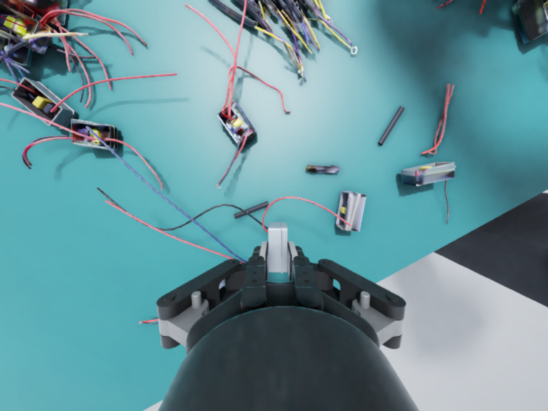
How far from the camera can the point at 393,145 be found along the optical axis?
0.777 feet

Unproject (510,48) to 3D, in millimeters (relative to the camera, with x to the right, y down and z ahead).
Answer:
(279, -185, 221)

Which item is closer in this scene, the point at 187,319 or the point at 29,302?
the point at 187,319

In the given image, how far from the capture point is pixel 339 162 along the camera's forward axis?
23.9cm

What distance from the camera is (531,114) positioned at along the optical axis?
23.4 cm

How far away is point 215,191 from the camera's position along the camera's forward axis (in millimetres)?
242

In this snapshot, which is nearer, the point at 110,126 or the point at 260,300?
the point at 260,300

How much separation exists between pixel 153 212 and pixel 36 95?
176 mm

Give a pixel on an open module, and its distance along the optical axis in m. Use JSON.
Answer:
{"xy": [233, 116], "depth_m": 0.211}

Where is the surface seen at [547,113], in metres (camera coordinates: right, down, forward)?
(0.343, -0.115, 0.234)

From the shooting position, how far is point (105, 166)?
0.234 m

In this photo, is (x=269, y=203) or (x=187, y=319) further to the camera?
(x=269, y=203)

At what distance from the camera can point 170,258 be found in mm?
256

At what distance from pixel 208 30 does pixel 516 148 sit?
40.6 centimetres

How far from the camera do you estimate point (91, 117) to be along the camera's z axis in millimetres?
224

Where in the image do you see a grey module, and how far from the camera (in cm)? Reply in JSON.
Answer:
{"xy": [275, 257], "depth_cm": 17.5}

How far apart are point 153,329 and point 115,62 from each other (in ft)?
1.150

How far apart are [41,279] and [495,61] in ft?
2.116

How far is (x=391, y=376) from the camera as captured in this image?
0.046 m
